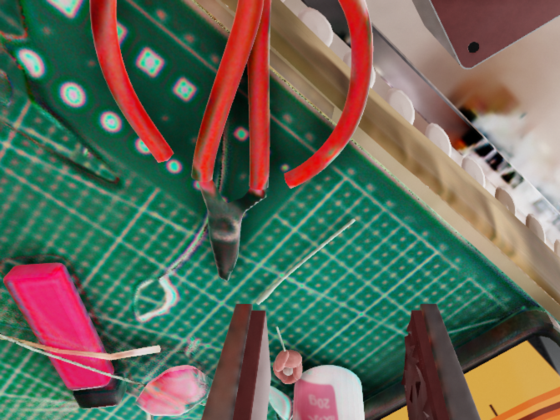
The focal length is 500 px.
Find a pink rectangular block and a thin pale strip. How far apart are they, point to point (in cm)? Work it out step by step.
Pink rectangular block: at (42, 306), depth ≈ 20.6 cm
Thin pale strip: at (135, 351), depth ≈ 22.3 cm
Gap across the image ≈ 3.9 cm
Depth gap = 22.3 − 20.6 = 1.7 cm
Straight-line distance = √(gap across the image² + depth gap²) = √(3.9² + 1.7²) = 4.3 cm
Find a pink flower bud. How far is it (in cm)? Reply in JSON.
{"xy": [289, 367], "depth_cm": 22.5}
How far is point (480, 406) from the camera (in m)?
0.235
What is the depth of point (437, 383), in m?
0.089
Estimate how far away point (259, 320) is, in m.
0.103
